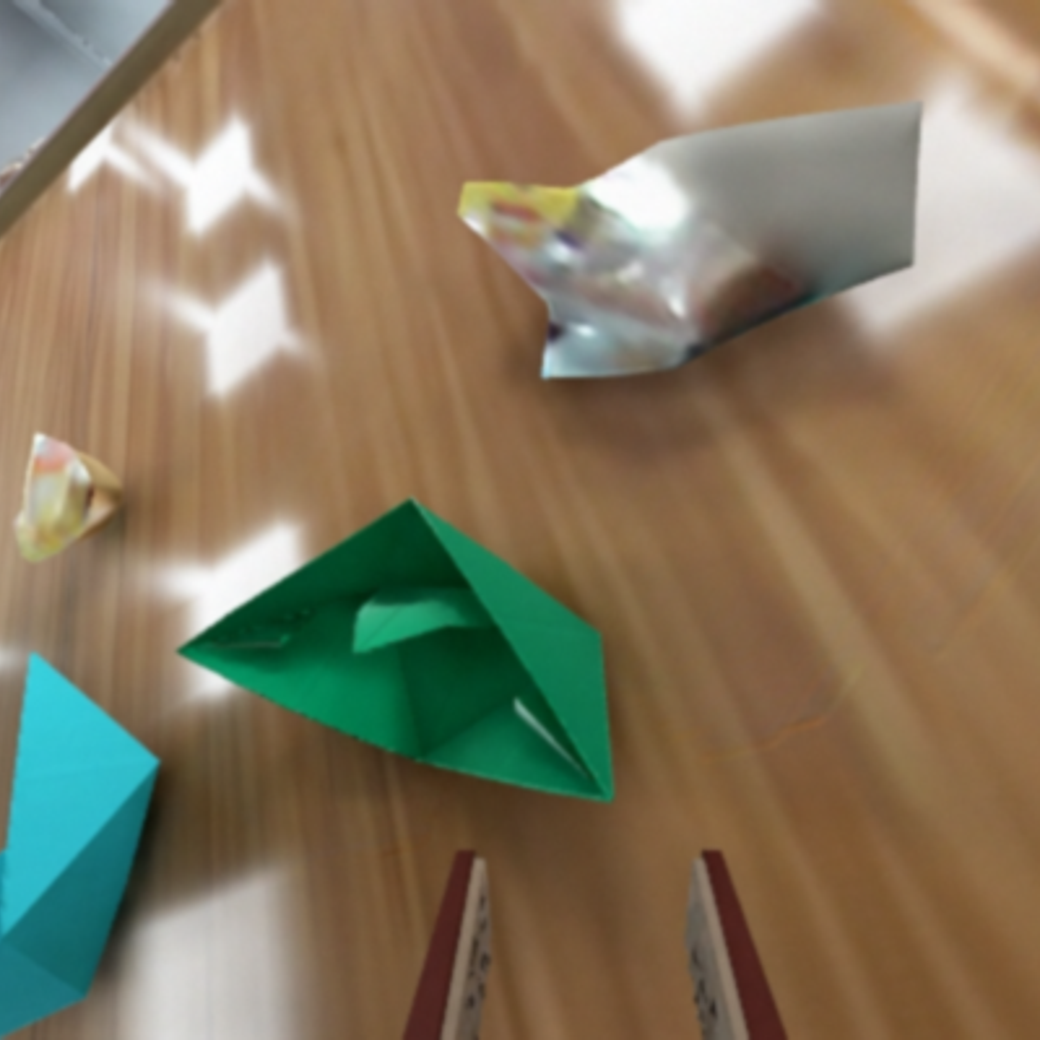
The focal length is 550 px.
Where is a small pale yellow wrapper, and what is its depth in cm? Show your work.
Position in the image: (63, 513)
Edge pixels: (58, 550), (82, 452)
Apparent size = sqrt((82 - 58)^2 + (550 - 452)^2) = 101 px
True size ≈ 6.2 cm
Distance from the camera = focal length * true size / apparent size = 550 * 6.2 / 101 = 33.8 cm
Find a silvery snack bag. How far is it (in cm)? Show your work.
Position in the image: (711, 269)
Edge pixels: (530, 284), (917, 200)
Apparent size = sqrt((917 - 530)^2 + (284 - 200)^2) = 396 px
True size ≈ 12.5 cm
Distance from the camera = focal length * true size / apparent size = 550 * 12.5 / 396 = 17.4 cm
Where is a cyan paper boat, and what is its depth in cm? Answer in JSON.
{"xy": [66, 856], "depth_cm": 23.5}
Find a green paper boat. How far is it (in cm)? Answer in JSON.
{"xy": [453, 640], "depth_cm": 22.4}
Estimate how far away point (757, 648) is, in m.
0.177
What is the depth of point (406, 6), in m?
0.392
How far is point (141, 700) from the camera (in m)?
0.307
